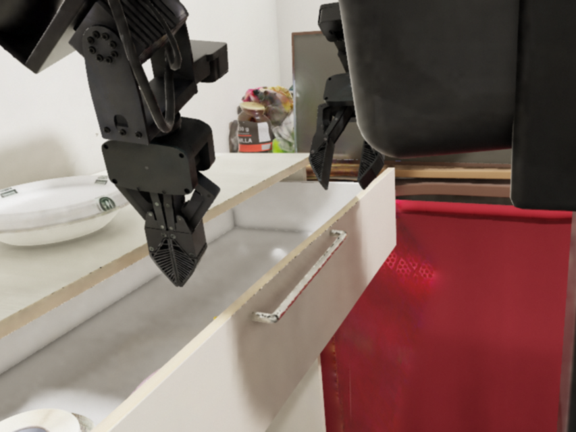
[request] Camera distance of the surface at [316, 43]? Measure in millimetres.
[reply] 1231 mm
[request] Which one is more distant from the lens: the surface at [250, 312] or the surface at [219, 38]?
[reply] The surface at [219, 38]
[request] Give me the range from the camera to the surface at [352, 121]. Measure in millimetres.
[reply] 808 mm
